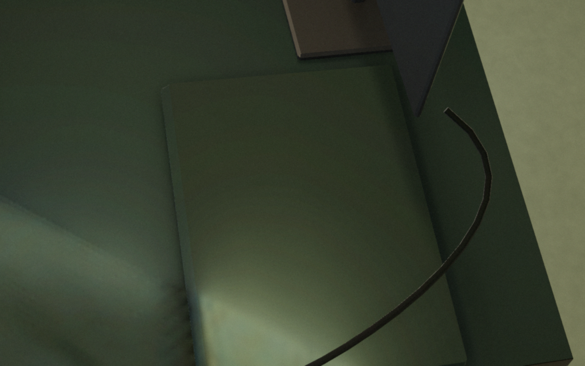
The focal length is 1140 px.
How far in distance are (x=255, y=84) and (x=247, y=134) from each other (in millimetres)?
67

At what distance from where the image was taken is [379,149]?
3.995ft

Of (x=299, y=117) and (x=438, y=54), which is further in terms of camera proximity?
(x=299, y=117)

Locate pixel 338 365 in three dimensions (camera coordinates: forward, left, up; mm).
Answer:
(1079, -43, -172)

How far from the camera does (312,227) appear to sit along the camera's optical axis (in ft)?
3.79

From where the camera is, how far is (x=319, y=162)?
1.20m

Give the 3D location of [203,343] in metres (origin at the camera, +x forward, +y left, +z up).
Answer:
(1.074, 0.084, -0.150)

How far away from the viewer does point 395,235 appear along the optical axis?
45.80 inches

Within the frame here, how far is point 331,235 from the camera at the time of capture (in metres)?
1.15

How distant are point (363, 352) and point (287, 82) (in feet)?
1.06

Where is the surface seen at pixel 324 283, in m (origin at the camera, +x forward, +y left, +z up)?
(1.124, -0.032, -0.099)

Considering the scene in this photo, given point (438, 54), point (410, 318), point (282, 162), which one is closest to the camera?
point (438, 54)

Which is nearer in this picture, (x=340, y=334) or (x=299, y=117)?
(x=340, y=334)

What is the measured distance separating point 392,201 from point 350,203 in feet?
0.14

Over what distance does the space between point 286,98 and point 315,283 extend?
0.22 m

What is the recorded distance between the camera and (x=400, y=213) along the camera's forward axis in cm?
117.8

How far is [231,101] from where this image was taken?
4.028 feet

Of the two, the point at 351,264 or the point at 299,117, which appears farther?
the point at 299,117

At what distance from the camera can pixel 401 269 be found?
114.3 cm

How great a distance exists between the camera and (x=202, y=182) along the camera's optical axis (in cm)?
116.9

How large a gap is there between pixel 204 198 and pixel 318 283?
0.15m

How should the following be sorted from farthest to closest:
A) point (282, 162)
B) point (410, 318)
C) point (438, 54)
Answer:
point (282, 162)
point (410, 318)
point (438, 54)

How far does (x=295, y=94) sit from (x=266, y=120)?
0.05 metres
